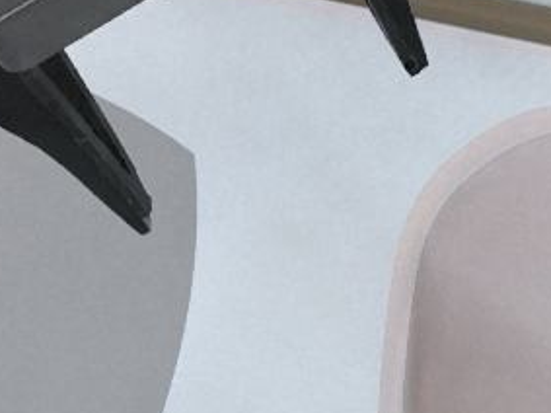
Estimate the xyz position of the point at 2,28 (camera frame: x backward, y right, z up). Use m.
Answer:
(-0.238, -0.047, 0.030)

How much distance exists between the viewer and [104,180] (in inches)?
12.91

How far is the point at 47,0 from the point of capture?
237 mm

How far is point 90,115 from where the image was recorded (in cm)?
34.6

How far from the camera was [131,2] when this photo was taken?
0.24 metres

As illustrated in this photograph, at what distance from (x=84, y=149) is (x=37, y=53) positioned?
0.260 feet

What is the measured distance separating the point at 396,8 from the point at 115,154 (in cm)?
7.9

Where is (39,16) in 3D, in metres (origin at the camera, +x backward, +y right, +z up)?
(-0.239, -0.040, 0.033)

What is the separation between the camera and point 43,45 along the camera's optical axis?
24.2cm

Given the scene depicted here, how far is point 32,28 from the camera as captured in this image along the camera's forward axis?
240 millimetres

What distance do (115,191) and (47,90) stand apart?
33 mm

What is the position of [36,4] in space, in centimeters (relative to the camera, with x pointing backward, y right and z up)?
(-23.7, -4.1, 3.4)

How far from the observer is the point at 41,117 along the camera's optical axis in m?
0.31

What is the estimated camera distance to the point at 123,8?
242 mm

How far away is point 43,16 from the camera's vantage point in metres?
0.24
